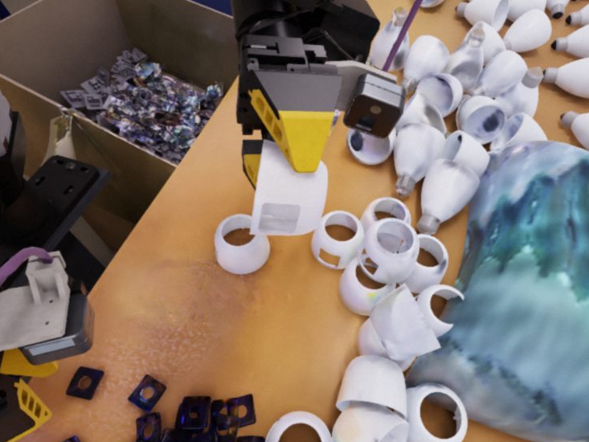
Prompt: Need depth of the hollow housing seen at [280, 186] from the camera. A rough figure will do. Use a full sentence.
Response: In this image, the depth of the hollow housing seen at [280, 186] is roughly 24 centimeters.

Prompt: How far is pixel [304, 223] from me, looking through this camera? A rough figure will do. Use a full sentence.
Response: Pixel [304, 223] has a depth from the camera of 26 centimeters.

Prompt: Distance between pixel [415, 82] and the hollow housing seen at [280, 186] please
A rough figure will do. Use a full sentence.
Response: The 3D distance between pixel [415, 82] and the hollow housing seen at [280, 186] comes to 49 centimeters.

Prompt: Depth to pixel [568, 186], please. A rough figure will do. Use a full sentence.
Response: From where the picture was taken, pixel [568, 186] is about 40 centimeters away.

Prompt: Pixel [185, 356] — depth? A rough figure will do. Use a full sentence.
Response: Looking through the camera, pixel [185, 356] is about 42 centimeters away.

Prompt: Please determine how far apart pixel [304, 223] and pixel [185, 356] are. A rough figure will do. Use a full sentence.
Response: The segment joining pixel [304, 223] and pixel [185, 356] has a length of 25 centimeters.

